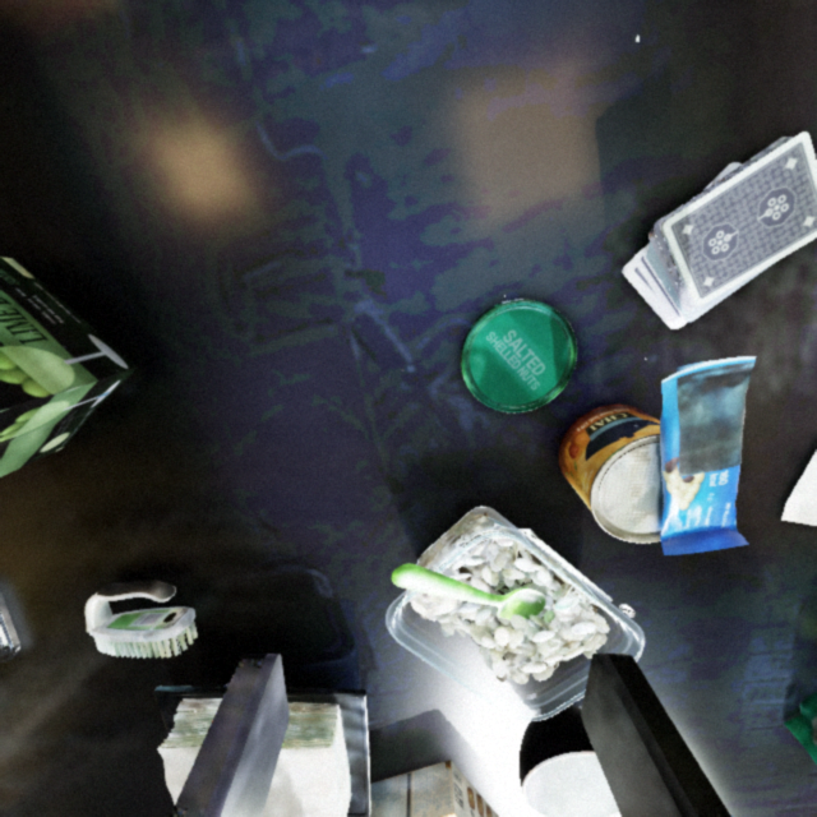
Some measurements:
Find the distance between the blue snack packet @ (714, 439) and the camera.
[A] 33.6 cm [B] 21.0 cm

B

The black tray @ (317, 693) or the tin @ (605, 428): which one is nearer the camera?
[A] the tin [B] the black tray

A

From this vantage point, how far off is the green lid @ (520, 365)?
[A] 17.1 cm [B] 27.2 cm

B

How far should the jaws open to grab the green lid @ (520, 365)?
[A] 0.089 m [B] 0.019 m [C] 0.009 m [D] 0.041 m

A

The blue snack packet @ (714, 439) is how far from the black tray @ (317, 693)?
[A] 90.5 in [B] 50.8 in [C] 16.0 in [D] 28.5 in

C

